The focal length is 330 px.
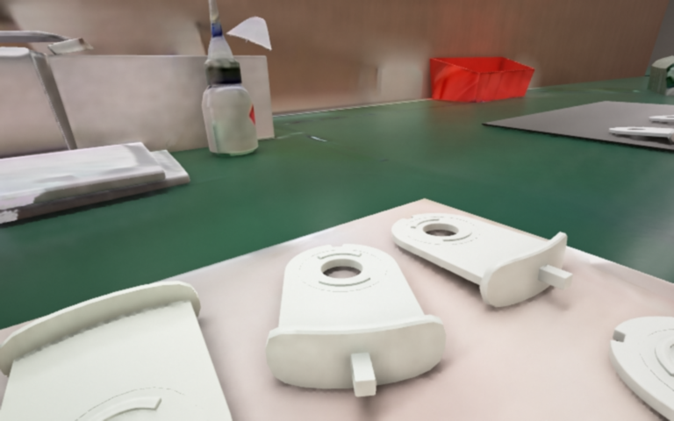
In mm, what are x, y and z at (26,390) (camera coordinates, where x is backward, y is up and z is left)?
(-96, -53, 90)

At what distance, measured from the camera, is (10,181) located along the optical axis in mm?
253

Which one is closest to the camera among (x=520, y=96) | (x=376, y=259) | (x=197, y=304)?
(x=197, y=304)

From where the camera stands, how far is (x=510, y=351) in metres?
0.119

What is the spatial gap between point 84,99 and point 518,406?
1.508ft

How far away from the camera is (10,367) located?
0.343 ft

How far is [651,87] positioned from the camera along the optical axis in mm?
1033

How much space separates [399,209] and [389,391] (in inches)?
5.78

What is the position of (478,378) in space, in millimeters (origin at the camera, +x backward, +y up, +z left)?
(-109, -56, -47)

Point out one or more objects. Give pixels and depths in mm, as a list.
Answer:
- small bottle [229,125]: 383 mm
- red bin [466,86]: 854 mm
- white plastic bracket [655,132]: 402 mm

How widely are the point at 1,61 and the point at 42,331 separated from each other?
349 mm

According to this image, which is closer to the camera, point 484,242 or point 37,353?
point 37,353

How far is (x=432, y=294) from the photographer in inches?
5.89

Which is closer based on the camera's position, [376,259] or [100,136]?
[376,259]

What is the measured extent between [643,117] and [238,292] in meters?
0.735

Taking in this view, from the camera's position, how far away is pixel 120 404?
3.62 inches

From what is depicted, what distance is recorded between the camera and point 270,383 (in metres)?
0.109

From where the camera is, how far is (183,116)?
420mm
